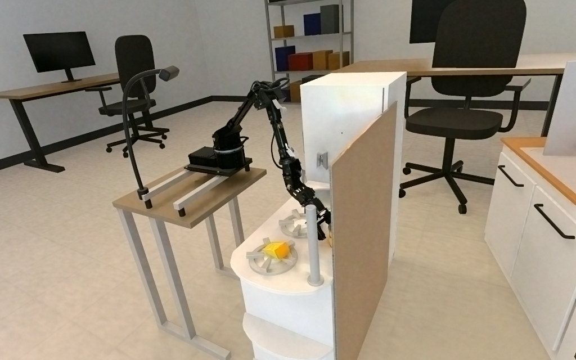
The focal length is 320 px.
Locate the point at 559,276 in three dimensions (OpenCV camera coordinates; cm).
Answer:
(84.3, 30.0, 100.7)

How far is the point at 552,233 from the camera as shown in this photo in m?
1.045

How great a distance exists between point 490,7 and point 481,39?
169 millimetres

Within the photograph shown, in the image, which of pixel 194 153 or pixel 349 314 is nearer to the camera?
pixel 349 314

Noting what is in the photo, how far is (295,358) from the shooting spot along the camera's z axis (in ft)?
2.808

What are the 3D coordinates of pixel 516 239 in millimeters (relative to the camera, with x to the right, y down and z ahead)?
(909, 236, 1288)

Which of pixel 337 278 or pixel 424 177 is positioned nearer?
pixel 337 278

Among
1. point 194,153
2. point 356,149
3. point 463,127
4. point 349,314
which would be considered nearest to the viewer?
point 356,149

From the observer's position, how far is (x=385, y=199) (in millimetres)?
1165

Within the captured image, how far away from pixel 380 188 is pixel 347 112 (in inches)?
10.97

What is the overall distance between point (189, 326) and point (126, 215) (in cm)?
46.9

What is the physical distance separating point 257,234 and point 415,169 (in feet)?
5.532

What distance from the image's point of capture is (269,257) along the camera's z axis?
33.62 inches

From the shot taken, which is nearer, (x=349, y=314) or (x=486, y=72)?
(x=349, y=314)

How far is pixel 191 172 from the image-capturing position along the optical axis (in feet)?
3.733

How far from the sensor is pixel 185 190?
110.3 cm

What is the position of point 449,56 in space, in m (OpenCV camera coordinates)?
(1.033, -0.792, 2.077)

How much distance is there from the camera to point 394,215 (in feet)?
4.695

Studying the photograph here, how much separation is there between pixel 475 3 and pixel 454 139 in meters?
0.807

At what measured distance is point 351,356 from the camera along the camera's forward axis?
104.1 centimetres

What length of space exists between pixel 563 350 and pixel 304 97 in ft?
3.724

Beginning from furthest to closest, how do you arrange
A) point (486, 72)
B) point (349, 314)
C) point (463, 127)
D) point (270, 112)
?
point (486, 72)
point (463, 127)
point (349, 314)
point (270, 112)

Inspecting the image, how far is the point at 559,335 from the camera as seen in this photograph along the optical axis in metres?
1.008
